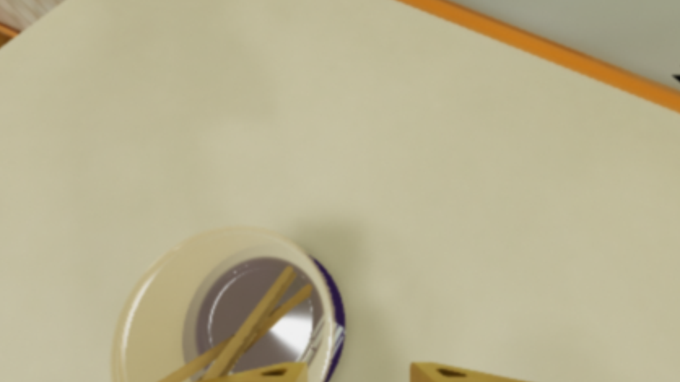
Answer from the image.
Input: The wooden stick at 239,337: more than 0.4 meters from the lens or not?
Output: no
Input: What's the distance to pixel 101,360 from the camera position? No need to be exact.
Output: around 0.22 meters
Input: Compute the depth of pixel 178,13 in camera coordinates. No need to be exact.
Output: around 0.34 meters
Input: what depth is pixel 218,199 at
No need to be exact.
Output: around 0.27 meters
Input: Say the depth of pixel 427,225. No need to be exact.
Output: around 0.27 meters
